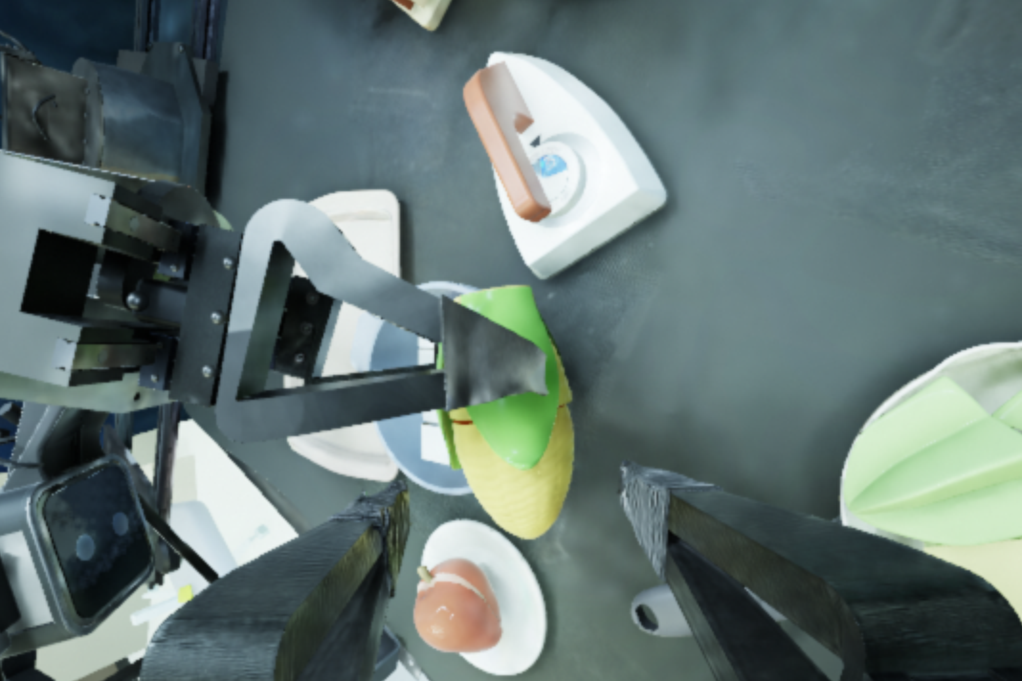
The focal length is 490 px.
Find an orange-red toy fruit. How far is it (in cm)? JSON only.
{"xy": [473, 580], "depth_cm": 29.9}
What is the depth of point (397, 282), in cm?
11.6
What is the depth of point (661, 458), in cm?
25.1
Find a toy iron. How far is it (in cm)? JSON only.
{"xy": [586, 194], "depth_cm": 24.0}
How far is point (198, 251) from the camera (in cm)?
10.4
